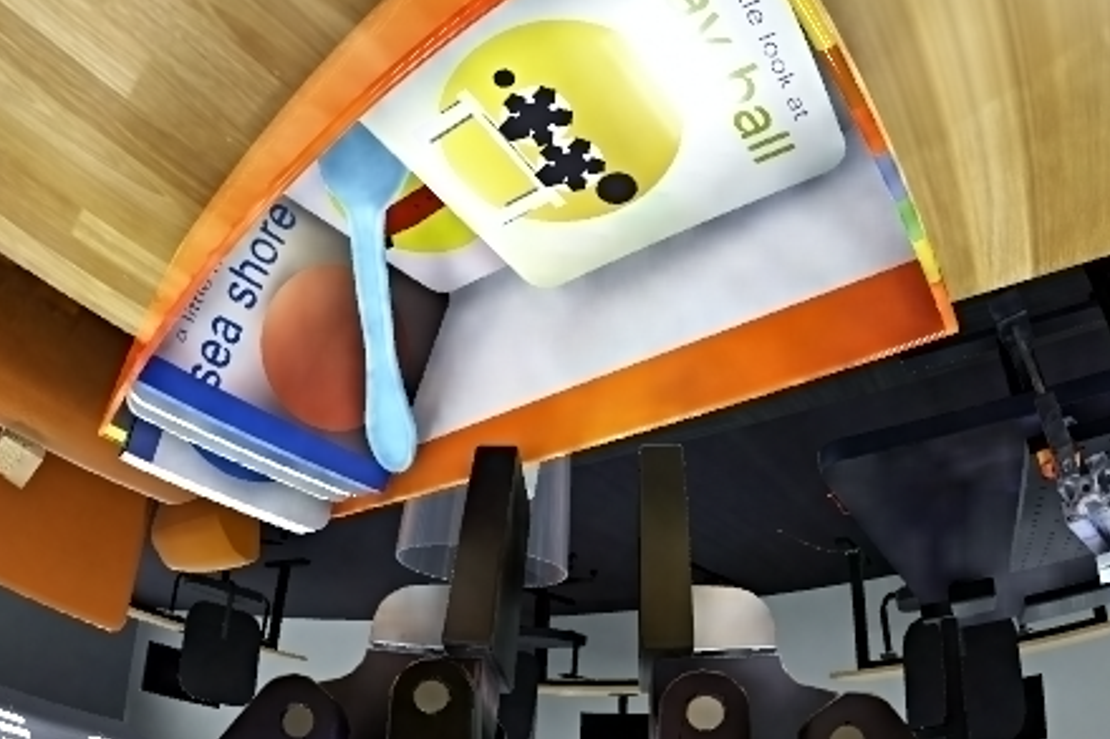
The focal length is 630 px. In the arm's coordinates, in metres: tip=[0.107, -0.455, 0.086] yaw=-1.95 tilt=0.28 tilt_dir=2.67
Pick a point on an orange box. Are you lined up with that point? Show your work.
Orange box: pixel (785, 303)
Where the gripper would land: (601, 170)
Gap right in the image ≈ 0.046 m
Gap up in the image ≈ -0.013 m
Image right, in the arm's axes = (cos(yaw), sin(yaw)) = (cos(-1.95), sin(-1.95)) = (-0.370, -0.929)
Image up, in the arm's axes = (-sin(yaw), cos(yaw)) = (0.929, -0.370)
Move = gap right · image right + gap up · image up = 0.046 · (-0.370, -0.929) + (-0.013) · (0.929, -0.370) = (-0.029, -0.038) m
New position = tip + move = (0.107, -0.455) + (-0.029, -0.038) = (0.078, -0.493) m
Length of the move = √((-0.029)² + (-0.038)²) = 0.048 m
Lined up (within 0.02 m)? 0.048 ≥ 0.02, so no
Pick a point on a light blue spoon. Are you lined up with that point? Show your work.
Light blue spoon: pixel (369, 162)
Where the gripper would land: (601, 170)
Gap right in the image ≈ -0.070 m
Gap up in the image ≈ -0.005 m
Image right, in the arm's axes = (cos(yaw), sin(yaw)) = (cos(-1.95), sin(-1.95)) = (-0.370, -0.929)
Image up, in the arm's axes = (-sin(yaw), cos(yaw)) = (0.929, -0.370)
Move = gap right · image right + gap up · image up = -0.070 · (-0.370, -0.929) + (-0.005) · (0.929, -0.370) = (0.021, 0.067) m
New position = tip + move = (0.107, -0.455) + (0.021, 0.067) = (0.128, -0.388) m
Length of the move = √(0.021² + 0.067²) = 0.070 m
Lined up (within 0.02 m)? 0.070 ≥ 0.02, so no
